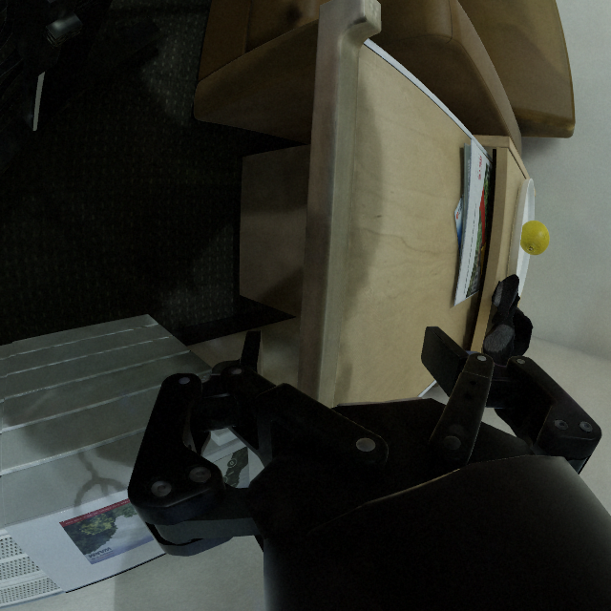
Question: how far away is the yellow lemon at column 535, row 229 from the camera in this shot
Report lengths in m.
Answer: Depth: 0.453 metres.

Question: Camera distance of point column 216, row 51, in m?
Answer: Close to 0.560 metres.

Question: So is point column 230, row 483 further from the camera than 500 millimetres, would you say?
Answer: nope

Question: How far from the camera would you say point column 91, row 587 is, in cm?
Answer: It's roughly 17.7 centimetres from the lens.

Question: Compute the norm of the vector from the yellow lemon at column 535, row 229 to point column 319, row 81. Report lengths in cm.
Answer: My estimate is 50.0 centimetres.

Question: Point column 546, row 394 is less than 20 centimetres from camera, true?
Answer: yep

